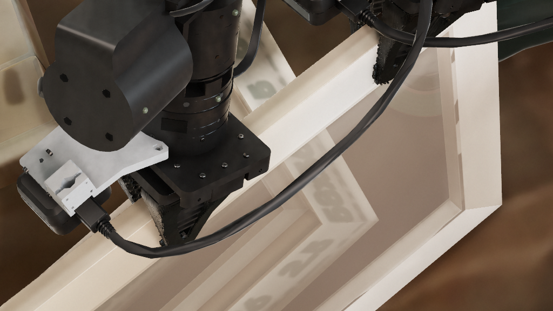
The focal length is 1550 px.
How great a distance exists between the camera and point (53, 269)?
931 millimetres

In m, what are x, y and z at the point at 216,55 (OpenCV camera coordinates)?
(-0.033, -0.055, 0.855)

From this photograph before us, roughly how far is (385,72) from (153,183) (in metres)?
0.19

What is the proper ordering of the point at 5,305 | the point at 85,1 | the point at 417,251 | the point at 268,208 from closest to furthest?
the point at 85,1, the point at 268,208, the point at 5,305, the point at 417,251

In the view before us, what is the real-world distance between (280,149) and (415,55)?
171 mm

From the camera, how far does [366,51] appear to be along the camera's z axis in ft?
3.23

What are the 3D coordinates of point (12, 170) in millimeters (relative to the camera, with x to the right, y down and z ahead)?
(-225, 13, 1324)

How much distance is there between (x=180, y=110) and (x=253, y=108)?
287mm

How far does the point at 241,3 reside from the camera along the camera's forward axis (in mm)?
851

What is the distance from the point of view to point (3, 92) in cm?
131.4

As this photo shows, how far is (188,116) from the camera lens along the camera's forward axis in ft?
2.88

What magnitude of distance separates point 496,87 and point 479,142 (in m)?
0.06

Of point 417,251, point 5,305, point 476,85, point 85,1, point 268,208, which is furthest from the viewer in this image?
point 417,251

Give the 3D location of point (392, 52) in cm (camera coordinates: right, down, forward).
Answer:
(7.4, -6.6, 98.5)

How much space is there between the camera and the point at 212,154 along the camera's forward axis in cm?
90.2

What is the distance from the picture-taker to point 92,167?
2.881 ft

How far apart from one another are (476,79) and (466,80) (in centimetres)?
1.3

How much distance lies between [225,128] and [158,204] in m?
0.06

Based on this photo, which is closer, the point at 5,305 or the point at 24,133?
the point at 5,305

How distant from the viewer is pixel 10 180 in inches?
52.53

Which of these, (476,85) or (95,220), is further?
(476,85)

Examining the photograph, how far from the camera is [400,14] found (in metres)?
0.95
